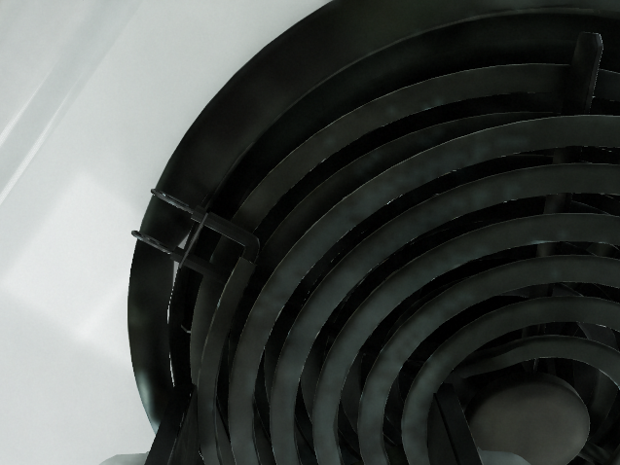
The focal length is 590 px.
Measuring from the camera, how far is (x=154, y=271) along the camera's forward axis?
0.597 ft

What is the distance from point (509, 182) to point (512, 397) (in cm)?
6.5

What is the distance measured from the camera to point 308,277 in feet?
0.573

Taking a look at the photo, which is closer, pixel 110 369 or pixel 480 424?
pixel 480 424

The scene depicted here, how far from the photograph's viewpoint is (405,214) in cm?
14.6

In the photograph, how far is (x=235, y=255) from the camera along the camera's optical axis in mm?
172

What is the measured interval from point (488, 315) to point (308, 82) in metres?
0.079

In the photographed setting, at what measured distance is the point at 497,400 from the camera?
0.550 ft

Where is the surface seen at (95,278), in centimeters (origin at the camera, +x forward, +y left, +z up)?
(18.7, 6.8, -1.5)

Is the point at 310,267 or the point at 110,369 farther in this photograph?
the point at 110,369

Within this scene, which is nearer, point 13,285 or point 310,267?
point 310,267

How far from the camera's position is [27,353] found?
0.651ft

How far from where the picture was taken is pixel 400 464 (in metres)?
0.185

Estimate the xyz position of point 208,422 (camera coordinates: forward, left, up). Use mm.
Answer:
(170, 29, -55)

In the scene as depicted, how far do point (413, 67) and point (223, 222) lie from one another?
0.230 feet

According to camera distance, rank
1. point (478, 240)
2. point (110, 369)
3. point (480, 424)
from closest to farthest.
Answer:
point (478, 240) < point (480, 424) < point (110, 369)

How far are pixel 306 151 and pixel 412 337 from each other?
0.058 metres

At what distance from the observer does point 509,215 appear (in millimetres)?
165

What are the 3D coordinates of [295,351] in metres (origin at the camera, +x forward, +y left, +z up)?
(0.161, 0.004, -0.033)

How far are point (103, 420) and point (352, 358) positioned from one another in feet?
0.336

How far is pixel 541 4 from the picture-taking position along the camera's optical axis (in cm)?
14.8

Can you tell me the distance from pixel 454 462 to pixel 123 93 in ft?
0.427

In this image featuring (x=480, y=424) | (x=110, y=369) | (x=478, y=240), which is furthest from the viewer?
(x=110, y=369)
